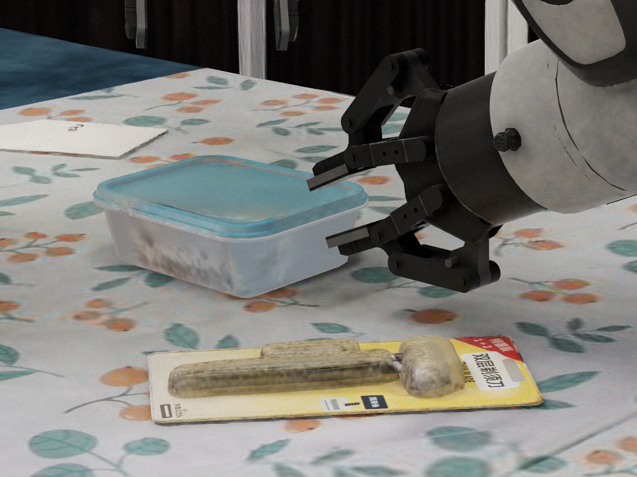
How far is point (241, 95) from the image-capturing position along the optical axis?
5.473 ft

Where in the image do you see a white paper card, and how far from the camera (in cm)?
[90,136], 153.5 cm

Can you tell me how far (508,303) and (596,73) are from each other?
0.274 meters

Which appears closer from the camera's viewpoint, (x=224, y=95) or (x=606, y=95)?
(x=606, y=95)

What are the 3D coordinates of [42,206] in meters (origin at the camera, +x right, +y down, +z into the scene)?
(-0.185, -0.022, 1.365)

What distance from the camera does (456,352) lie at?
107.6 cm

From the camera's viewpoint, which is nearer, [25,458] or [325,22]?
[25,458]

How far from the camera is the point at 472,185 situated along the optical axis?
39.84 inches

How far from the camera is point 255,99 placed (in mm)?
1653

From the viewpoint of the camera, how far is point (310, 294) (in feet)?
3.867

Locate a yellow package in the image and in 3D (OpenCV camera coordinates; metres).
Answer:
(175, 383), at (-0.072, 0.073, 1.019)

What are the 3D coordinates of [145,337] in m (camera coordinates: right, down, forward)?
(-0.095, 0.054, 1.113)

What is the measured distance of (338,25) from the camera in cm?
222.2

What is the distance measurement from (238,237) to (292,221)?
0.038m

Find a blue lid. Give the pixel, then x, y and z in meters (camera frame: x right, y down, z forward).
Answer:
(235, 200), at (-0.049, -0.023, 1.208)

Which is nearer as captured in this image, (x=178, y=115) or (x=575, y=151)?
(x=575, y=151)

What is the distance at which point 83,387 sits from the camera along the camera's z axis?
3.420 ft

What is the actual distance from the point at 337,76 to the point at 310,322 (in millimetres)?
1133

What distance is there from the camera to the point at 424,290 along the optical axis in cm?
118.2

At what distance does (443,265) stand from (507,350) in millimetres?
57
